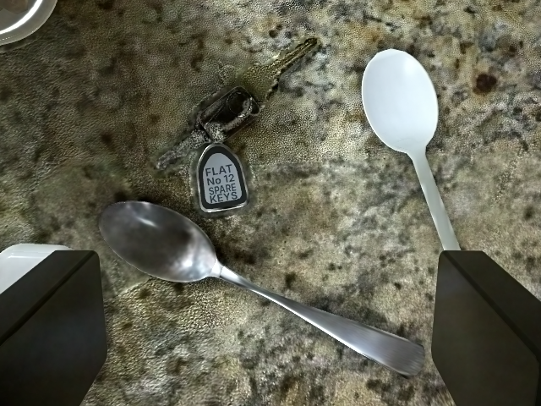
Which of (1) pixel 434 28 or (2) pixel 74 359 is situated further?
(1) pixel 434 28

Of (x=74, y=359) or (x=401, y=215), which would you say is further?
(x=401, y=215)

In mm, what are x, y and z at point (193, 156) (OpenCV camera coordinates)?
(-40, -24, 262)

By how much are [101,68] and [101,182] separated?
0.197 feet

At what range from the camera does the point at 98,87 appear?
26.5 centimetres

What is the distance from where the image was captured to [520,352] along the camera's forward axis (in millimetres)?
58

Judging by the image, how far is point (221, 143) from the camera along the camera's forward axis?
0.259 meters

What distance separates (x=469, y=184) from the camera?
10.24 inches

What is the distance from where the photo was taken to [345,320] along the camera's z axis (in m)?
0.246

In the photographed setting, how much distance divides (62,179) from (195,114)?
7.7 cm

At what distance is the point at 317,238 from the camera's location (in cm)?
25.9

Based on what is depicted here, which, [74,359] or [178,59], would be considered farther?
[178,59]

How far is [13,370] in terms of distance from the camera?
0.059 m

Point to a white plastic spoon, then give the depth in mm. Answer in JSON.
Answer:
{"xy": [403, 108], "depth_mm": 260}

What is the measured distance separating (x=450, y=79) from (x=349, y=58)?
2.10 inches

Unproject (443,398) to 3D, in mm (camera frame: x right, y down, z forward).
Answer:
(87, 98, 254)

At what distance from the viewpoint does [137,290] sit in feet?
0.847

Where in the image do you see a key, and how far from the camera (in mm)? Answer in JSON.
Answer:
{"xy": [217, 193], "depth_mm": 257}

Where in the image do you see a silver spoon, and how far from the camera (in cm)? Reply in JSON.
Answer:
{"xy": [179, 253], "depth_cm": 25.7}

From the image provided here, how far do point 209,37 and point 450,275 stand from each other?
218 mm
